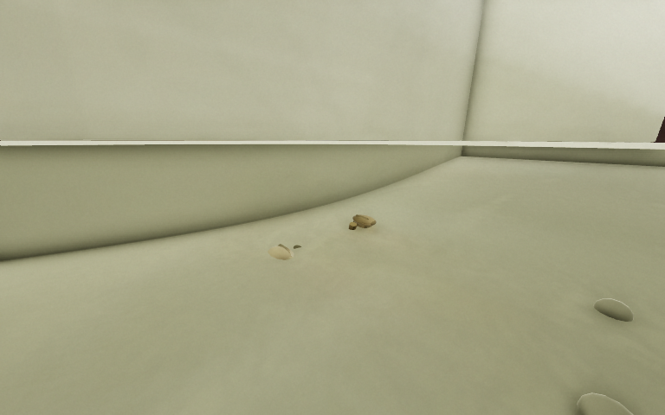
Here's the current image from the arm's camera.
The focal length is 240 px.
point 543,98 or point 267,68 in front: Point 267,68
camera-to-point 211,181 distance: 3.7 inches
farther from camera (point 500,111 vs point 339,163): Point 500,111
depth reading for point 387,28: 5.2 inches
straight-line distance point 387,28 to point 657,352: 6.1 inches
